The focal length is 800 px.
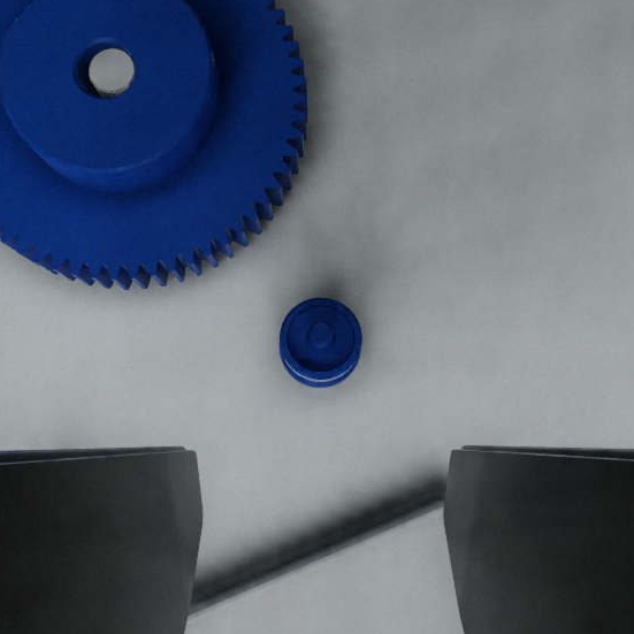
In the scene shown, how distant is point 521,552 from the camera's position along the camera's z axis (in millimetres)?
64

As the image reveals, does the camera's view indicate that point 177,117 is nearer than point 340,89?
Yes

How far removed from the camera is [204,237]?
0.439 feet

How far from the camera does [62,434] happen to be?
0.456 ft

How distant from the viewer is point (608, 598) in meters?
0.05

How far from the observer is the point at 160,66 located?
0.416 ft

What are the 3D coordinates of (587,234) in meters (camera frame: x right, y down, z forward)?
(0.049, -0.015, 0.145)

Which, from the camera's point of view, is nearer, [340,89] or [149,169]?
[149,169]

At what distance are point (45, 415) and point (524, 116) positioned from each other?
0.10m

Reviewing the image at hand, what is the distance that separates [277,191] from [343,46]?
0.03 metres

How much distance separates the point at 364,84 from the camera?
0.15 m

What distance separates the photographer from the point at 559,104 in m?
0.15

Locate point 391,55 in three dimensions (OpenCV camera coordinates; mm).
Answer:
(14, -48, 149)

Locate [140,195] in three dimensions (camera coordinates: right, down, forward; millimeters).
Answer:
(-29, -20, 135)

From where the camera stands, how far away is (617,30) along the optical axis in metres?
0.15

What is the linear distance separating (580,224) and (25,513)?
122 millimetres

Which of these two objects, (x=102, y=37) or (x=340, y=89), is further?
(x=340, y=89)

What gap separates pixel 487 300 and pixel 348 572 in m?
0.05

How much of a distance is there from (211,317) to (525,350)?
56 millimetres

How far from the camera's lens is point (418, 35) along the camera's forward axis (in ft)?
0.49
